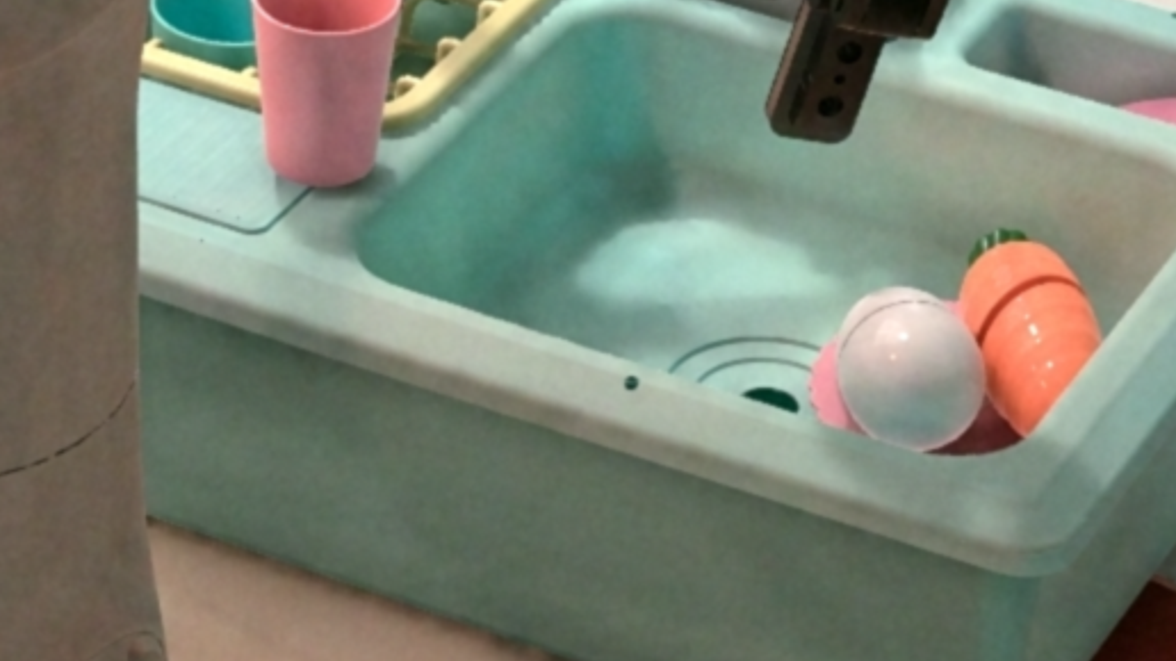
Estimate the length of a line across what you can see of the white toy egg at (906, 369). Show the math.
Real span ≈ 4.1 cm
Edge pixels: (836, 369), (983, 369)
Apparent span = 983 - 836 = 147 px
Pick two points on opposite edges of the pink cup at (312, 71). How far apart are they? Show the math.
Real span ≈ 3.6 cm
Edge pixels: (258, 71), (389, 71)
Apparent span = 389 - 258 = 131 px
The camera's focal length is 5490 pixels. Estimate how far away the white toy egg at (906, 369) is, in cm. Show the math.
Distance = focal length · real span / apparent span = 5490 · 4.1 / 147 = 153.1 cm
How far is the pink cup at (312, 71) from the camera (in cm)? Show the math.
Distance = focal length · real span / apparent span = 5490 · 3.6 / 131 = 150.9 cm
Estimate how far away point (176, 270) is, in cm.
149.8
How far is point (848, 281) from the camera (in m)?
1.613
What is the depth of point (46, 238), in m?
1.302
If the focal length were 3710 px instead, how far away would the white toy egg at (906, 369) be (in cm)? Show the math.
Distance = focal length · real span / apparent span = 3710 · 4.1 / 147 = 103.5 cm
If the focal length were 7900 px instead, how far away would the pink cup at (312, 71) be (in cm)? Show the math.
Distance = focal length · real span / apparent span = 7900 · 3.6 / 131 = 217.1 cm
